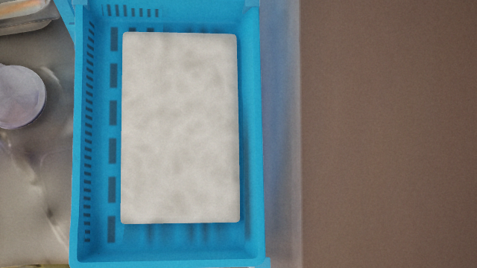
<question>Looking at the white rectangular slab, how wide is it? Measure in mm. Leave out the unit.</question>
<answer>124</answer>
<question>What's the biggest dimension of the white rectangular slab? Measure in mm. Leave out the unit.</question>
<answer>207</answer>
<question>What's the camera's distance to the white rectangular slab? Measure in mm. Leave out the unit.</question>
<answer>673</answer>
